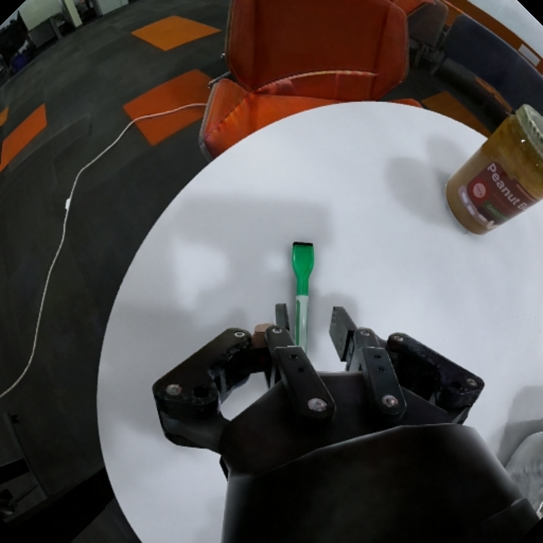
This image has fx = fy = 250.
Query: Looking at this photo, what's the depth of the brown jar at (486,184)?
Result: 0.181 m
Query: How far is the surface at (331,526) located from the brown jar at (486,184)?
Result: 0.292 m
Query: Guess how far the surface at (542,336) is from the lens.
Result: 0.211 m
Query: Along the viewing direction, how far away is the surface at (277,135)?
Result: 0.268 m
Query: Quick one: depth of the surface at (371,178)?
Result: 0.257 m
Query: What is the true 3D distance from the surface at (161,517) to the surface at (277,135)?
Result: 0.447 m
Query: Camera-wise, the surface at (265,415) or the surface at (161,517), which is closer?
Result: the surface at (265,415)
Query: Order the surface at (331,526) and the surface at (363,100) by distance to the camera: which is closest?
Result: the surface at (331,526)
